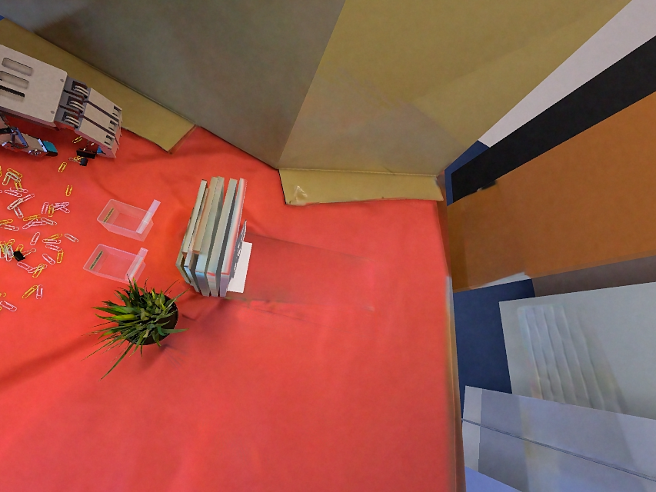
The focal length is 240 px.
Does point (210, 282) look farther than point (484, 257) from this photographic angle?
No

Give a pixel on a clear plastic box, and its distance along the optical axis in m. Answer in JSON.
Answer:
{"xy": [102, 258], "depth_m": 0.464}

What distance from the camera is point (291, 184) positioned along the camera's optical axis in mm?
736

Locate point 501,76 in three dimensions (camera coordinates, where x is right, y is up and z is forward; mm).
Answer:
(491, 489, 730)

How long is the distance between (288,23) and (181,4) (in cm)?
21.2

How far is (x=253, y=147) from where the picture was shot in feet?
2.253

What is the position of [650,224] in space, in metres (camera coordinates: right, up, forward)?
(0.858, 0.059, 0.714)

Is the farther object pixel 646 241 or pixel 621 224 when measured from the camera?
pixel 621 224

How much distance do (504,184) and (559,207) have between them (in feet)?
0.839

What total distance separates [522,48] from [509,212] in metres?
0.602

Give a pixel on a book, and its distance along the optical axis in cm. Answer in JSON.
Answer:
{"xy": [210, 198], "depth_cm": 39.0}

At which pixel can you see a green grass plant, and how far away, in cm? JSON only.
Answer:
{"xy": [148, 312], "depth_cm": 40.0}

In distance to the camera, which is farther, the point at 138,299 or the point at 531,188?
the point at 531,188

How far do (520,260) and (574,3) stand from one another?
2.406 ft

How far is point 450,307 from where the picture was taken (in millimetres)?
877

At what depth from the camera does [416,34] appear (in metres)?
0.492

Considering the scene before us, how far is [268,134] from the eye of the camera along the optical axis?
24.90 inches

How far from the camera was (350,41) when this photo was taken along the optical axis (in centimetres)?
44.7

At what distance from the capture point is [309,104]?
54.8 cm

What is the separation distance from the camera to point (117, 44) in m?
0.527
